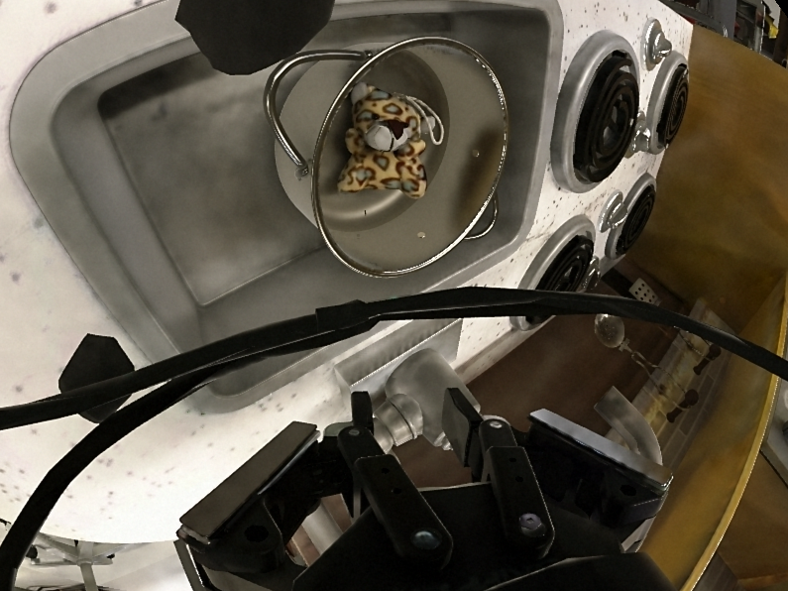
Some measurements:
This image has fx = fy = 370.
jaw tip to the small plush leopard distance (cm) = 15
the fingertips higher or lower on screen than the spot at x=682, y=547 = higher
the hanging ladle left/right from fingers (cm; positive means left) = -27
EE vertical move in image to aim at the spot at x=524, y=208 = up
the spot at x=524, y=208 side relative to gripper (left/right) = right
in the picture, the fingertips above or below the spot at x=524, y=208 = below
